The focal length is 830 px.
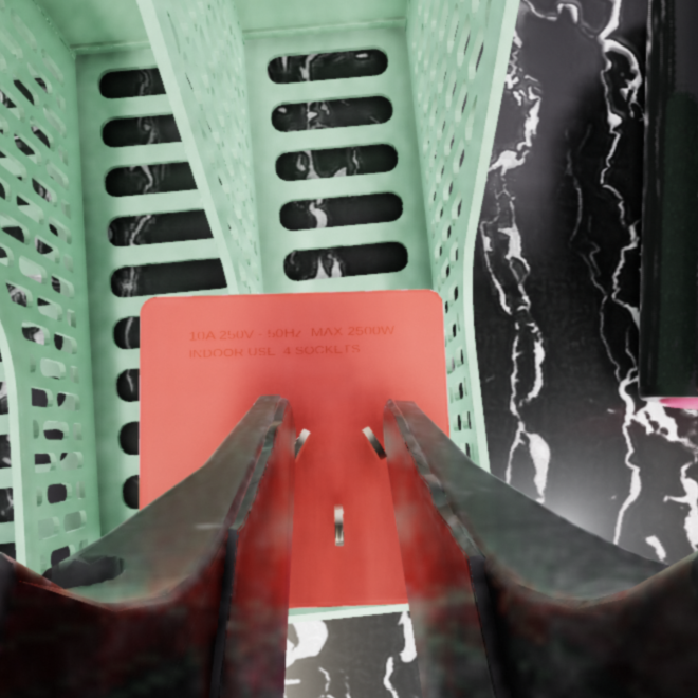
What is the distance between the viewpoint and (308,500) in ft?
0.521

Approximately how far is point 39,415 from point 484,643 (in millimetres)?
267

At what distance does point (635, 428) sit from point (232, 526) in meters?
0.322

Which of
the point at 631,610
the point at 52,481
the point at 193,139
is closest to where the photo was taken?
the point at 631,610

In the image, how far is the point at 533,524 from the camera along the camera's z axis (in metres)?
0.088

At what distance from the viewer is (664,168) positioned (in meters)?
0.343

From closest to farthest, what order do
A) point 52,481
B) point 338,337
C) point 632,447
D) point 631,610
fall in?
point 631,610 < point 338,337 < point 52,481 < point 632,447

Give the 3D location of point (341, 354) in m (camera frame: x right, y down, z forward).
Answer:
(-0.002, 0.001, 0.162)

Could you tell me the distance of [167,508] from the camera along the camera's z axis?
0.093 meters

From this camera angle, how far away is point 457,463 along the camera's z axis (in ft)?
0.356

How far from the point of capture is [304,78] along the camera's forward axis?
1.296ft

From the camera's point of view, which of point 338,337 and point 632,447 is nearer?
point 338,337

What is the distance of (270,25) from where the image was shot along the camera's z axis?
38.2 centimetres

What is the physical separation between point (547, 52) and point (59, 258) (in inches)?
9.67

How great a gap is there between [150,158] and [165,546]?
0.331 m

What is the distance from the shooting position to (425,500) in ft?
0.341

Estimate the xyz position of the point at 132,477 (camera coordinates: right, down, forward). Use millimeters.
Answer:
(-97, 58, 375)

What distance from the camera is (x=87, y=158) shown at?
15.18 inches

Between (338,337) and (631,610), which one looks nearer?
(631,610)

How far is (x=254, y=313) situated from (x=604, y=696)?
12.4 cm

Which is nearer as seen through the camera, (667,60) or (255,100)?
(667,60)

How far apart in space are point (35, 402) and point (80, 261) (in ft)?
0.220

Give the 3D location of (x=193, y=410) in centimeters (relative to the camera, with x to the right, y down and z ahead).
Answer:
(-3.0, 1.2, 16.1)
